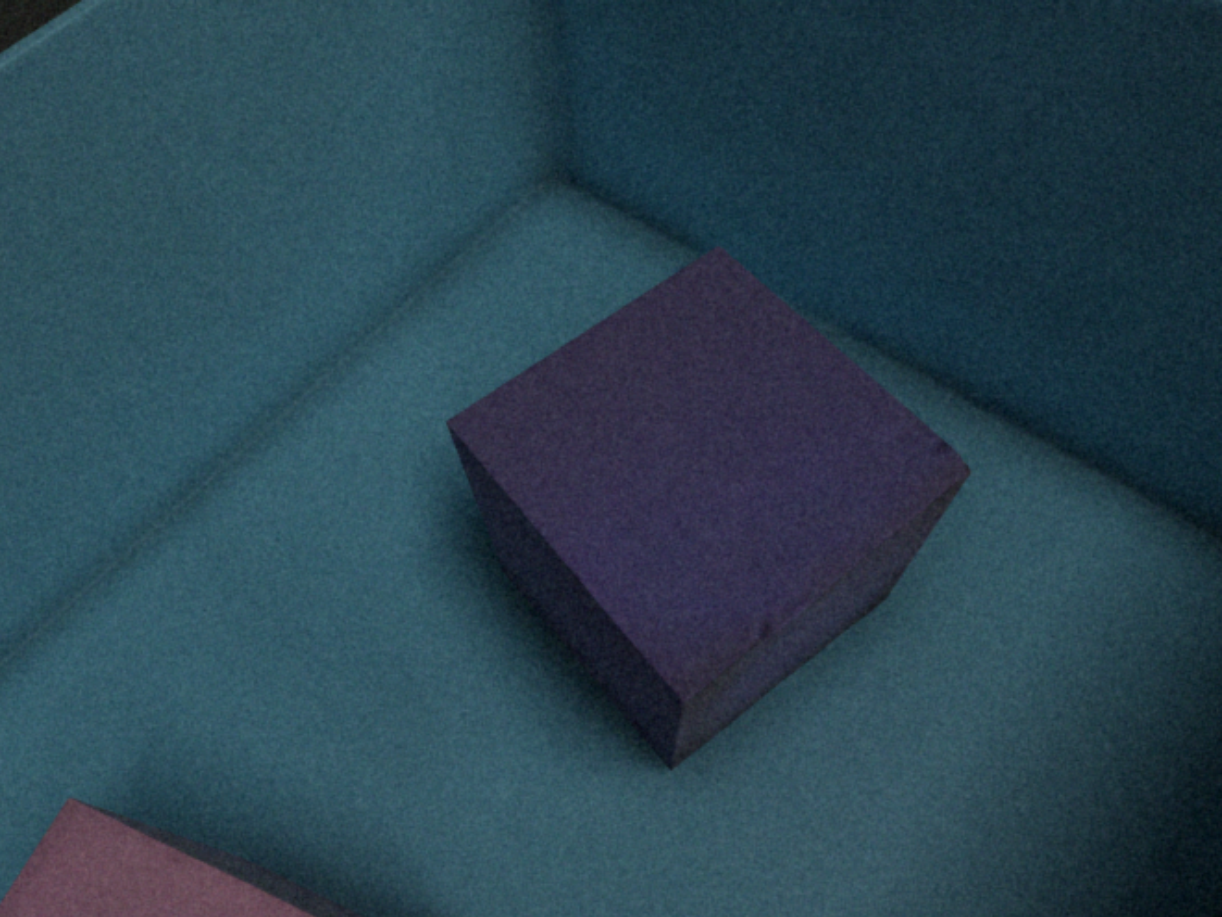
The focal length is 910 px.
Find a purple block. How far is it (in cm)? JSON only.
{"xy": [691, 421], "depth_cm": 14.9}
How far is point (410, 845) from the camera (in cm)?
18.0
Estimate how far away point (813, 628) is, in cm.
15.9
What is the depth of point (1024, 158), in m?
0.17
